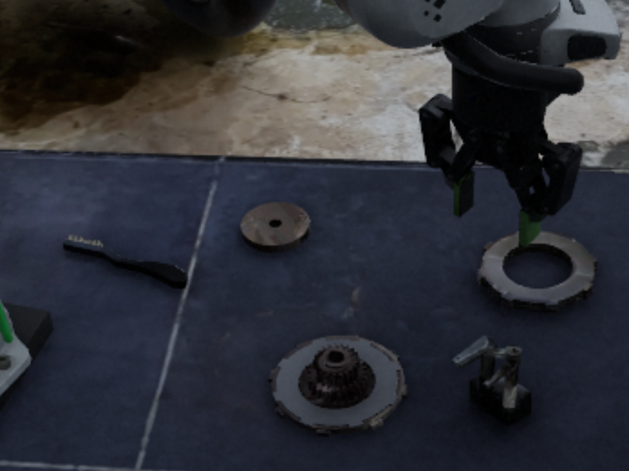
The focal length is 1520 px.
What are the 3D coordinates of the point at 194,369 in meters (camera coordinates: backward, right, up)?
(-1.282, -0.102, -0.113)

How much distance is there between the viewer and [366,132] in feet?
6.016

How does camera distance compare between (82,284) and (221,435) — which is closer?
(221,435)

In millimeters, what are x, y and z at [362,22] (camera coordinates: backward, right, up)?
(-1068, 34, 149)

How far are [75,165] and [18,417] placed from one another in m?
0.348

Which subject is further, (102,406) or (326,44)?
(326,44)

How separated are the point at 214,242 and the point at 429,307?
0.719 ft

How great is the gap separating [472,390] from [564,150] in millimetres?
205

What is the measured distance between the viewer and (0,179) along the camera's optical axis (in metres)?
1.507

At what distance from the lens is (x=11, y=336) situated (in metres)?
1.284

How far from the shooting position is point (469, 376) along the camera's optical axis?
49.44 inches

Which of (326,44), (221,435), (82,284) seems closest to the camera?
(221,435)

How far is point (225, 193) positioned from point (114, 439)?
0.326 m

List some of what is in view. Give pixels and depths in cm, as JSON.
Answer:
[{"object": "small brown metal disc", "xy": [293, 226], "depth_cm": 140.7}, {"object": "grey metal mechanism", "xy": [492, 397], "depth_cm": 120.4}, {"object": "black handled wire brush", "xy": [181, 282], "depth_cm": 135.6}]

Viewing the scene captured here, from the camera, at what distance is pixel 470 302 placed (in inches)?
52.19

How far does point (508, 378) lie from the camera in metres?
1.184

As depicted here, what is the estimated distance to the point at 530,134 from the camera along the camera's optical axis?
1.195 m

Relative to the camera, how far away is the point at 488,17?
1.111 metres
